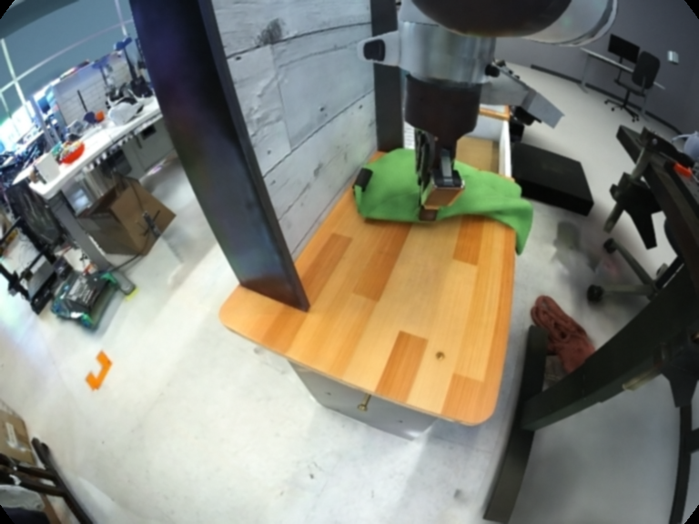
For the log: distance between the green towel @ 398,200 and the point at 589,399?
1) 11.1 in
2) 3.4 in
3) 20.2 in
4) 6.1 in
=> 3) 20.2 in
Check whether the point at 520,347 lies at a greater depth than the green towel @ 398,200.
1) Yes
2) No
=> 1) Yes
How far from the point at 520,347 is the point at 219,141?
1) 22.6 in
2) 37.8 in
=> 2) 37.8 in
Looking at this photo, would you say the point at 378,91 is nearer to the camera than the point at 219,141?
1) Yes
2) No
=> 2) No
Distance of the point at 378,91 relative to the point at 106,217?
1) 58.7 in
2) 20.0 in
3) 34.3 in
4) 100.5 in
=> 1) 58.7 in
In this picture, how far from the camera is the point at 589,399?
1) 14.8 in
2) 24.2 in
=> 1) 14.8 in
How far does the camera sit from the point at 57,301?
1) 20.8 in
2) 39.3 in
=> 2) 39.3 in
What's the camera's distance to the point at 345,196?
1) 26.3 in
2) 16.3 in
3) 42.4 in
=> 2) 16.3 in
